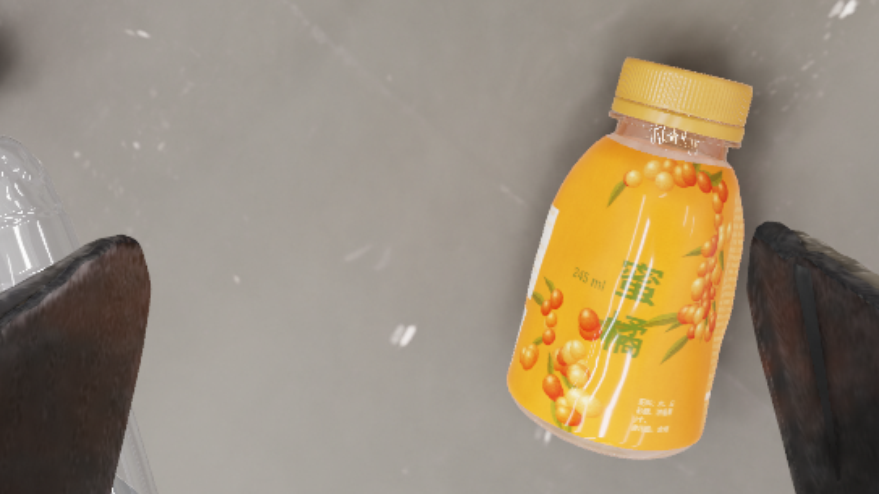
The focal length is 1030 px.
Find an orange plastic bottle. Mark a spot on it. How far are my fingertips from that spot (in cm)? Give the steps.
Where the fingertips would meet: pixel (449, 219), depth ≈ 14.1 cm
Orange plastic bottle: pixel (590, 368), depth ≈ 29.9 cm
Ahead = object depth - fingertip depth = 29.9 - 14.1 = 15.8 cm
Right of the fingertips ≈ 4.2 cm
Down from the fingertips ≈ 5.5 cm
Distance = √(ahead² + right² + down²) = √(15.8² + 4.2² + 5.5²) = 17.2 cm
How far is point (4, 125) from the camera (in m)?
0.378
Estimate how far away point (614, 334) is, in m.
0.297
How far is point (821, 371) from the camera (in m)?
0.121
